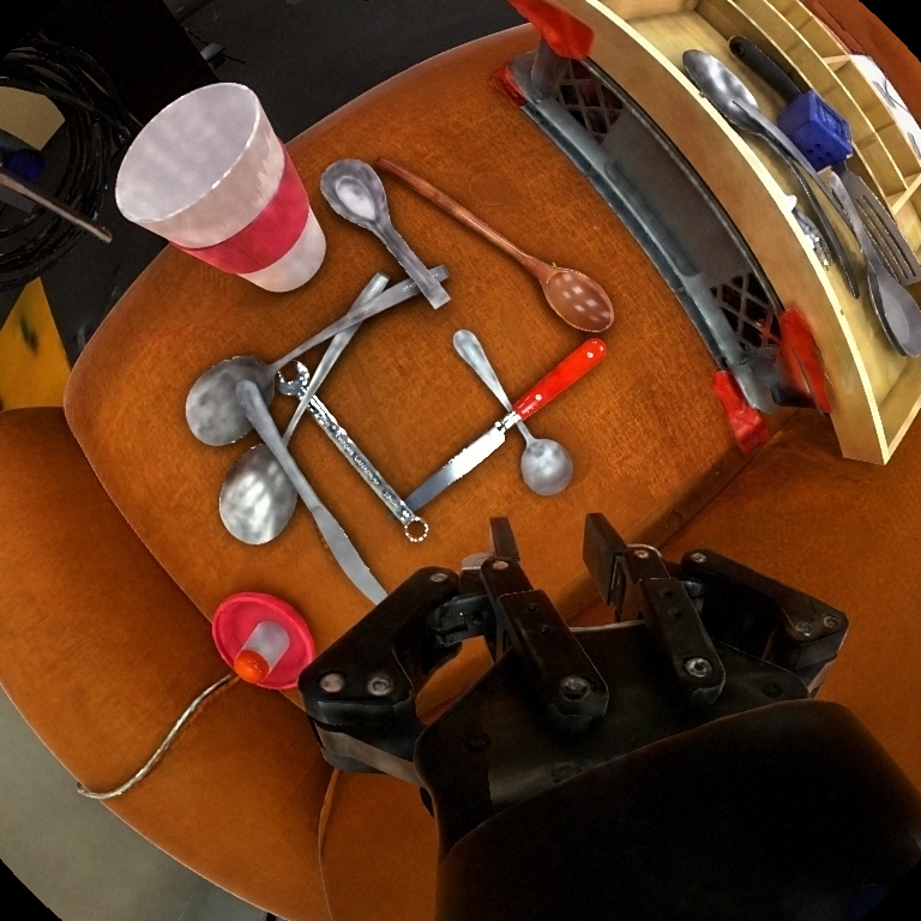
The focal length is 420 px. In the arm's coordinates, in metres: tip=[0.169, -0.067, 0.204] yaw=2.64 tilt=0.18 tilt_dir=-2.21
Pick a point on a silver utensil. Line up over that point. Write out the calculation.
Silver utensil: at (752, 113)
Going straight down, the gripper lands at: (503, 485)
Error right in the picture ≈ 0.171 m
Error up in the picture ≈ 0.260 m
Picture right, in the arm's axes = (cos(yaw), sin(yaw)) = (cos(2.64), sin(2.64)) = (-0.877, 0.481)
Picture up, in the arm's axes = (-sin(yaw), cos(yaw)) = (-0.481, -0.877)
Move = error right × picture right + error up × picture up = 0.171 × (-0.877, 0.481) + 0.260 × (-0.481, -0.877) = (-0.275, -0.146) m
New position = tip + move = (0.169, -0.067) + (-0.275, -0.146) = (-0.106, -0.213) m
Length of the move = √((-0.275)² + (-0.146)²) = 0.311 m
Lined up before moving (within 0.02 m)? 0.311 ≥ 0.02, so no
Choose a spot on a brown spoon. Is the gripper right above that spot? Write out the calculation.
Brown spoon: at (578, 300)
Going straight down, the gripper lands at: (503, 485)
Error right in the picture ≈ 0.063 m
Error up in the picture ≈ 0.143 m
Picture right, in the arm's axes = (cos(yaw), sin(yaw)) = (cos(2.64), sin(2.64)) = (-0.877, 0.481)
Picture up, in the arm's axes = (-sin(yaw), cos(yaw)) = (-0.481, -0.877)
Move = error right × picture right + error up × picture up = 0.063 × (-0.877, 0.481) + 0.143 × (-0.481, -0.877) = (-0.124, -0.095) m
New position = tip + move = (0.169, -0.067) + (-0.124, -0.095) = (0.045, -0.162) m
Length of the move = √((-0.124)² + (-0.095)²) = 0.156 m
Lined up (within 0.02 m)? 0.156 ≥ 0.02, so no
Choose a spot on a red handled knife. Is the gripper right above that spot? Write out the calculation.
Red handled knife: at (465, 463)
Going straight down, the gripper lands at: (503, 485)
Error right in the picture ≈ -0.028 m
Error up in the picture ≈ 0.019 m
Picture right, in the arm's axes = (cos(yaw), sin(yaw)) = (cos(2.64), sin(2.64)) = (-0.877, 0.481)
Picture up, in the arm's axes = (-sin(yaw), cos(yaw)) = (-0.481, -0.877)
Move = error right × picture right + error up × picture up = -0.028 × (-0.877, 0.481) + 0.019 × (-0.481, -0.877) = (0.015, -0.030) m
New position = tip + move = (0.169, -0.067) + (0.015, -0.030) = (0.184, -0.097) m
Length of the move = √(0.015² + (-0.030)²) = 0.034 m
Lined up (within 0.02 m)? 0.034 ≥ 0.02, so no
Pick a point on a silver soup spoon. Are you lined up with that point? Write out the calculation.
Silver soup spoon: at (350, 182)
Going straight down, the gripper lands at: (503, 485)
Error right in the picture ≈ -0.116 m
Error up in the picture ≈ 0.252 m
Picture right, in the arm's axes = (cos(yaw), sin(yaw)) = (cos(2.64), sin(2.64)) = (-0.877, 0.481)
Picture up, in the arm's axes = (-sin(yaw), cos(yaw)) = (-0.481, -0.877)
Move = error right × picture right + error up × picture up = -0.116 × (-0.877, 0.481) + 0.252 × (-0.481, -0.877) = (-0.019, -0.277) m
New position = tip + move = (0.169, -0.067) + (-0.019, -0.277) = (0.150, -0.344) m
Length of the move = √((-0.019)² + (-0.277)²) = 0.278 m
Lined up (within 0.02 m)? 0.278 ≥ 0.02, so no
